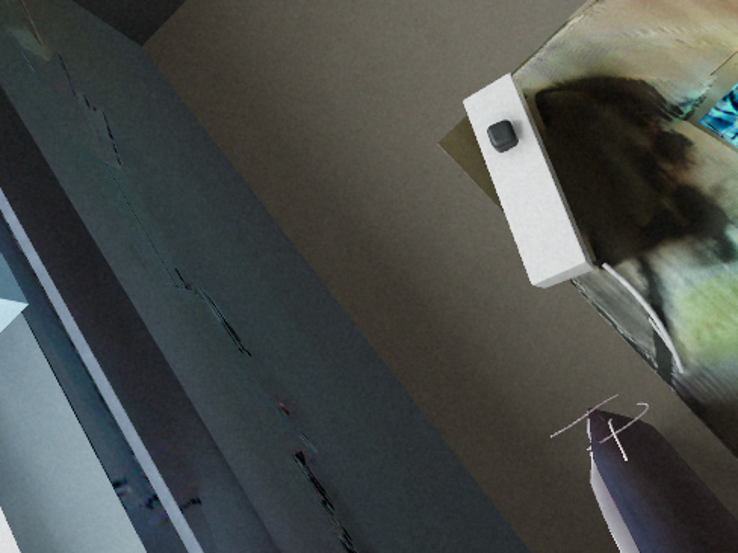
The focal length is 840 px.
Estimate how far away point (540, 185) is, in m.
0.757
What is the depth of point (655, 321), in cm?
71.9
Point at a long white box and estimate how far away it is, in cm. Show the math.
Pixel: (511, 142)
Edge pixels: (486, 86), (564, 280)
Size in pixels = √((564 − 486)² + (280 − 86)²) = 209 px
True size ≈ 20.0 cm
Depth = focal length × true size ÷ size in pixels = 840 × 20.0 ÷ 209 = 80.4 cm
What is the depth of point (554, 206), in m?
0.746
